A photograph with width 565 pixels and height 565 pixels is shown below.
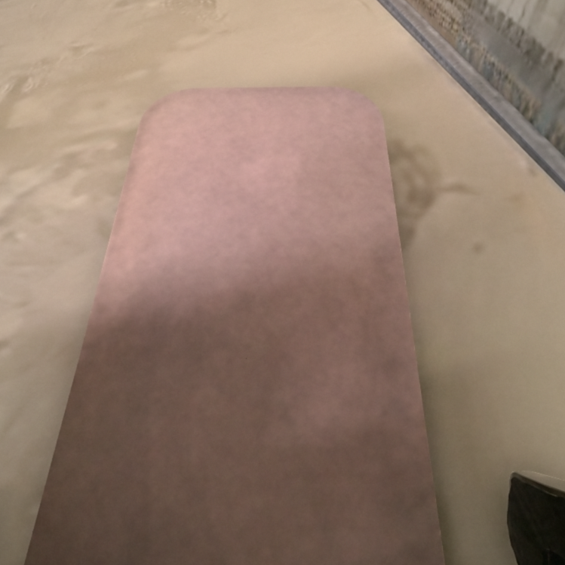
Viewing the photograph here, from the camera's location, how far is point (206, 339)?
8.8 centimetres

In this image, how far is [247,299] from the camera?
9.1 centimetres

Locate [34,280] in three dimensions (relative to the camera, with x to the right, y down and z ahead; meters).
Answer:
(-0.075, -0.001, 0.134)

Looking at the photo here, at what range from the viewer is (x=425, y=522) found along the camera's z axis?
7.0 cm

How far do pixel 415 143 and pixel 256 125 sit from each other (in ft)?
0.22

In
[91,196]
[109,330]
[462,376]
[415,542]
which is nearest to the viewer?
[415,542]

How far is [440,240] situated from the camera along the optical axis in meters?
0.13

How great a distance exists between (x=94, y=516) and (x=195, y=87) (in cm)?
15.4

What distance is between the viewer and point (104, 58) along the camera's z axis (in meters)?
0.18

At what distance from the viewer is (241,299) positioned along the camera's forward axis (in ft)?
0.30

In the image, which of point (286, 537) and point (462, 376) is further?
point (462, 376)

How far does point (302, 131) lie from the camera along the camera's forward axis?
114 millimetres

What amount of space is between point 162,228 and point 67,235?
57mm

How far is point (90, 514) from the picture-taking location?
0.07 metres

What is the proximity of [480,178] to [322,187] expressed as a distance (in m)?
0.07

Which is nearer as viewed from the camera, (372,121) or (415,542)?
(415,542)

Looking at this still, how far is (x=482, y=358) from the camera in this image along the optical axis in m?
0.11

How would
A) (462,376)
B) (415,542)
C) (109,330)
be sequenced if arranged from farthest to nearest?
(462,376) > (109,330) > (415,542)

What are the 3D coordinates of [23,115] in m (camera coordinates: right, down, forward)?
(-0.099, -0.064, 0.169)

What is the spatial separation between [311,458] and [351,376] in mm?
16

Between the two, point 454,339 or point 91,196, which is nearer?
point 454,339

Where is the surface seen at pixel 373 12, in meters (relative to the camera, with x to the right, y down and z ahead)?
(0.043, -0.126, 0.192)

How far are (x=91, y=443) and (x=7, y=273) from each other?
8.1 centimetres
